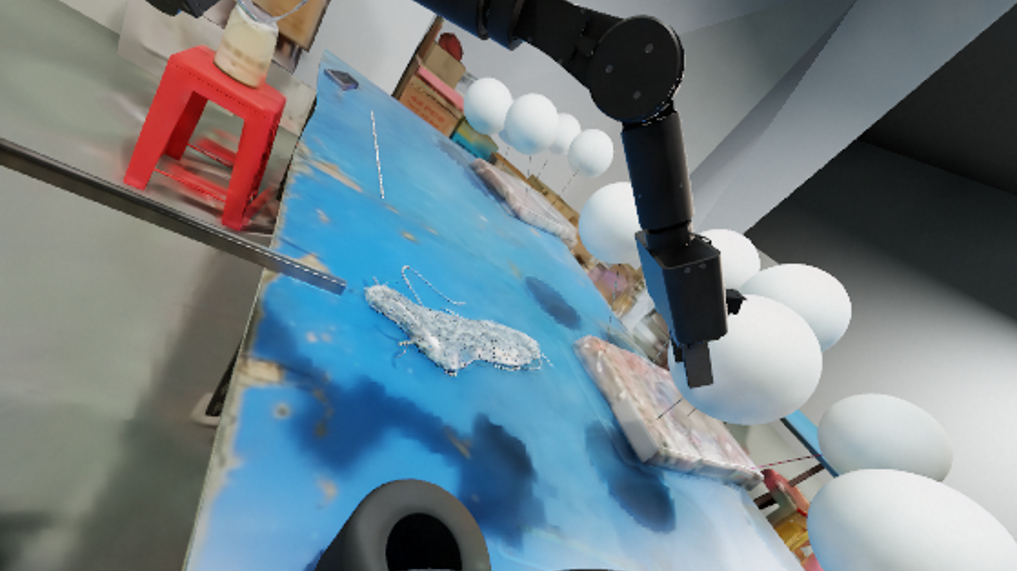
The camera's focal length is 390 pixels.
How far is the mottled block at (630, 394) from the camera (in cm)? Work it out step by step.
Real size ≈ 48.0 cm
Edges: (573, 341), (722, 479)
Size in the image = √((722 - 573)² + (479 - 341)²) = 203 px
Depth = focal length × real size / size in the image = 390 × 48.0 / 203 = 92.2 cm
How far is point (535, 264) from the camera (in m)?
1.32
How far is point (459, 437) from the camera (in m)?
0.50
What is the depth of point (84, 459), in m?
0.79
